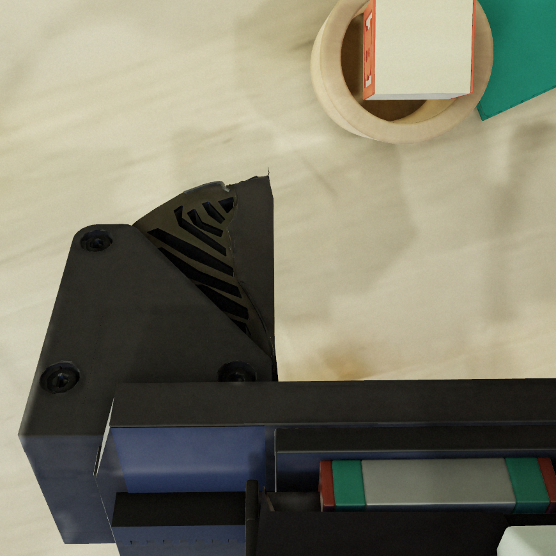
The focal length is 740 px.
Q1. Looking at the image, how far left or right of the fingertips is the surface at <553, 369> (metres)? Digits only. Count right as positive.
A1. 0.078

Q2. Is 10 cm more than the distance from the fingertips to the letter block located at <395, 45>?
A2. yes

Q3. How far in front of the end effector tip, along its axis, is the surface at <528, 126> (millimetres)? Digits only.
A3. 99

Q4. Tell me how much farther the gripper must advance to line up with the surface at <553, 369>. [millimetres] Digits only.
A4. 41

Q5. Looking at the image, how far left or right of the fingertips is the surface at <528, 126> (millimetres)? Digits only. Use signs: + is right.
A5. 61

